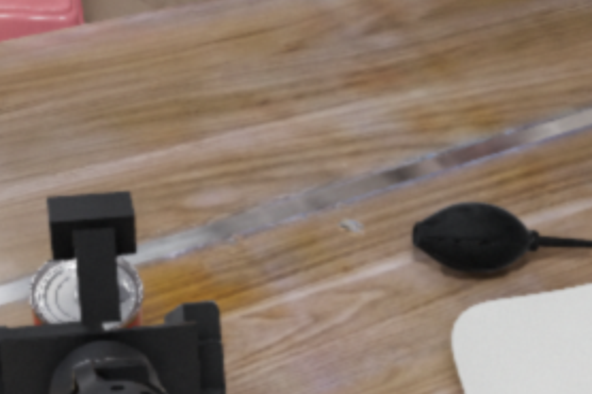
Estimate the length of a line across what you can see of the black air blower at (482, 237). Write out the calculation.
Real span ≈ 11.5 cm
Endpoints: (410, 237), (559, 237)
Apparent span = 559 - 410 = 149 px
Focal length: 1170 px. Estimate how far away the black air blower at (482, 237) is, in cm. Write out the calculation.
Depth = focal length × real span / apparent span = 1170 × 11.5 / 149 = 90.3 cm
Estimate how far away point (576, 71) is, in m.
1.046
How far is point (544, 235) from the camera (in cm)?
91.1
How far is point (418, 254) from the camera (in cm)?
88.5
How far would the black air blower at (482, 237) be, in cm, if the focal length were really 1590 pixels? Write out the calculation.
Depth = focal length × real span / apparent span = 1590 × 11.5 / 149 = 122.7 cm
